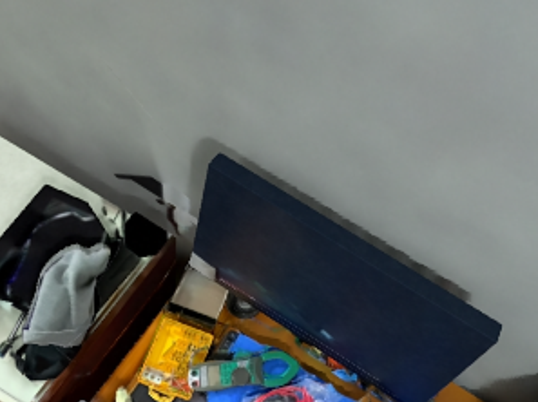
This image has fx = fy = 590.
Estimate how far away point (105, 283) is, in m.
1.196
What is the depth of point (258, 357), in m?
1.129
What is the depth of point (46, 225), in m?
1.175
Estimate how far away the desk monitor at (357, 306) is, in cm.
98.8
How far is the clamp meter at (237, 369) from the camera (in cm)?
112.1
